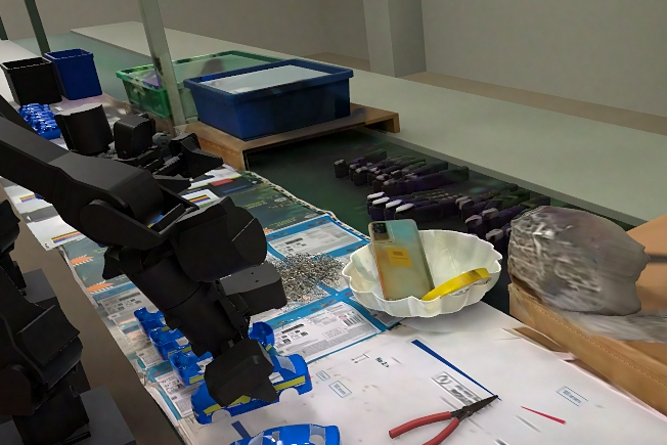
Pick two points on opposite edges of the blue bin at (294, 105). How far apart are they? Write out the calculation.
True size: about 41.7 cm
Edges: (197, 113), (349, 84)
Size in pixels = sqrt((349 - 197)^2 + (113 - 84)^2) = 155 px
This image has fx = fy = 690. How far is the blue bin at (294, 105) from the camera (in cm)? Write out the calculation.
Distance = focal length * true size / size in pixels = 690 * 41.7 / 155 = 185.6 cm
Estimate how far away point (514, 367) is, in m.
0.838
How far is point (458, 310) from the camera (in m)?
0.932
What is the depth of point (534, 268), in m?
0.875
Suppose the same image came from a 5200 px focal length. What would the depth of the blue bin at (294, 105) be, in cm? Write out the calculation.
Distance = focal length * true size / size in pixels = 5200 * 41.7 / 155 = 1399.0 cm
